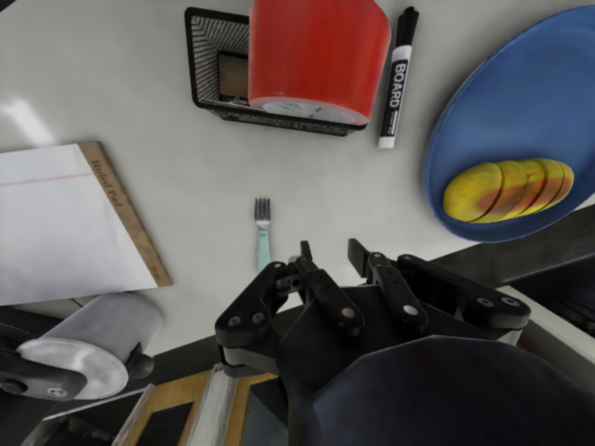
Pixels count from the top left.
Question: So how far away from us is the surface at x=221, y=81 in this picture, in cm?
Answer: approximately 18.1 centimetres

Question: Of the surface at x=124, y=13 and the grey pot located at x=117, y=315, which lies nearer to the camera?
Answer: the surface at x=124, y=13

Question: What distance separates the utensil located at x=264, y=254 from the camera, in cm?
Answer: approximately 26.1 centimetres

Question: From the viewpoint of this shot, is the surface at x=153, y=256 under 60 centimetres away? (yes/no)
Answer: yes

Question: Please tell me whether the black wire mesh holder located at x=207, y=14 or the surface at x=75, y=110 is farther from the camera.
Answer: the surface at x=75, y=110

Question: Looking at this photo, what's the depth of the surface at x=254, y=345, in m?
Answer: approximately 0.072 metres

